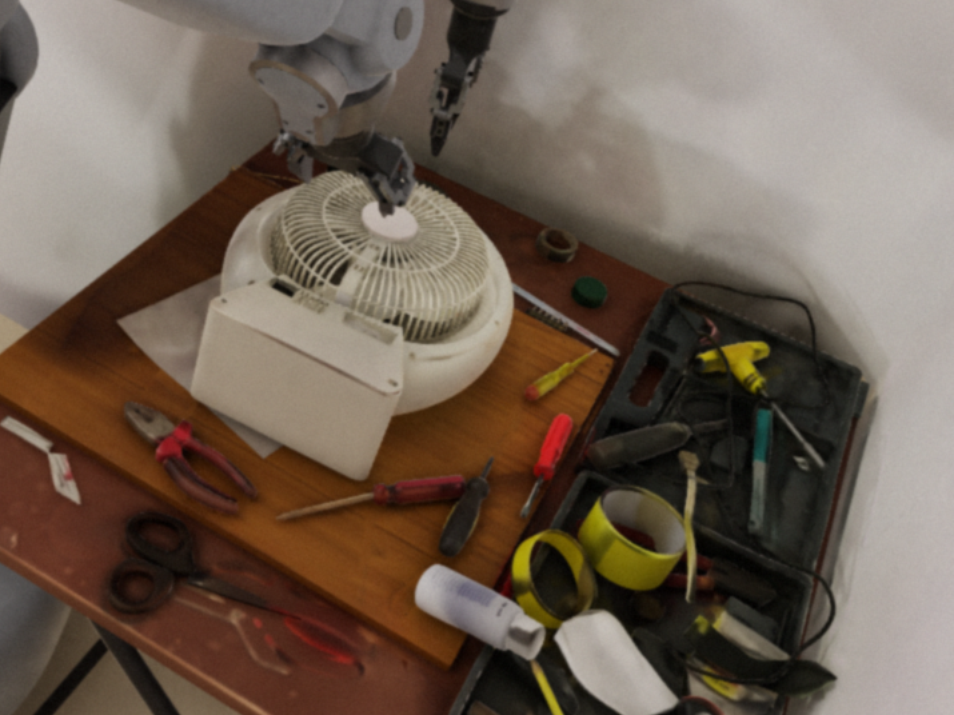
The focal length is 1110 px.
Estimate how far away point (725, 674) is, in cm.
91.1
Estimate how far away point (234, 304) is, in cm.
96.2
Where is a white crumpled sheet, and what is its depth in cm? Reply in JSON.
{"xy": [602, 646], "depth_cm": 91.5}
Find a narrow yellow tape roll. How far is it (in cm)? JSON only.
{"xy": [562, 542], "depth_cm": 98.0}
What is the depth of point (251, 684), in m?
0.855
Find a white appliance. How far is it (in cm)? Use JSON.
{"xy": [398, 339], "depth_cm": 99.5}
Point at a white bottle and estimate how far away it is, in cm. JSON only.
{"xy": [452, 599], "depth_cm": 89.0}
